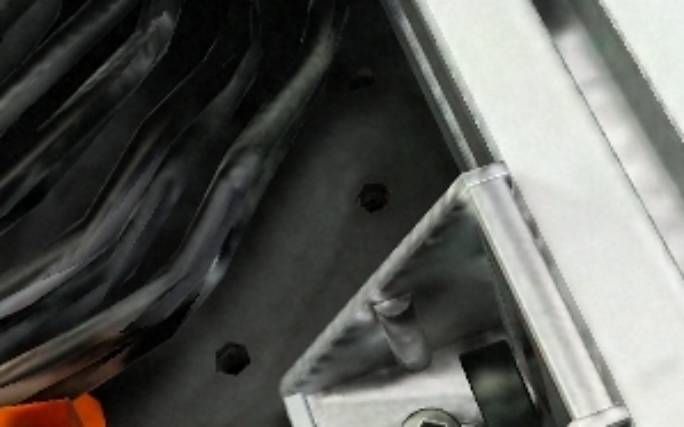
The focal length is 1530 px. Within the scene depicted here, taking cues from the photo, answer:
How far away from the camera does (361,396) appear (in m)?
0.229

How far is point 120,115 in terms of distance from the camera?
272 mm

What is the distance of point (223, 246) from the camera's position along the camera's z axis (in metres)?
0.240

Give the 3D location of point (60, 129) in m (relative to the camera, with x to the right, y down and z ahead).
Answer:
(-0.042, -0.012, 0.229)

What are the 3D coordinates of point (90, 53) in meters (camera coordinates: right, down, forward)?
(-0.046, -0.029, 0.281)

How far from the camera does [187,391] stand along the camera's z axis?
241 mm

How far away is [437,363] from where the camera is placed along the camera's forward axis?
0.230 meters

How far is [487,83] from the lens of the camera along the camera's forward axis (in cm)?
21.3

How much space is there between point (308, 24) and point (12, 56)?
0.162ft

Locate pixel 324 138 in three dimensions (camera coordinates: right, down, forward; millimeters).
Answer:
(-3, -13, 262)

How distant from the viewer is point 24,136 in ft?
0.897

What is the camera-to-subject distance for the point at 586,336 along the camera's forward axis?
0.191 m

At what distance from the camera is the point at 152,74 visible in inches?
10.86

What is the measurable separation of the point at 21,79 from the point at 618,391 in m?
0.100
